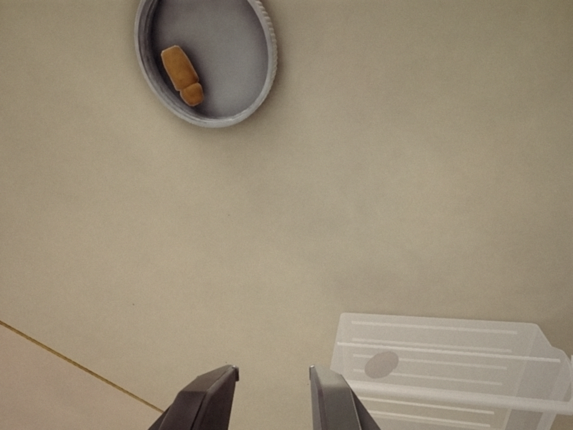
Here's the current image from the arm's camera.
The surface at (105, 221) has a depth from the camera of 0.179 meters.
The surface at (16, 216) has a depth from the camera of 0.191 meters.
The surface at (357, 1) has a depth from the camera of 0.110 meters.
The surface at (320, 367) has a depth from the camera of 0.099 meters.
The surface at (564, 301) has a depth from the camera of 0.149 meters.
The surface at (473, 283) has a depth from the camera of 0.154 meters.
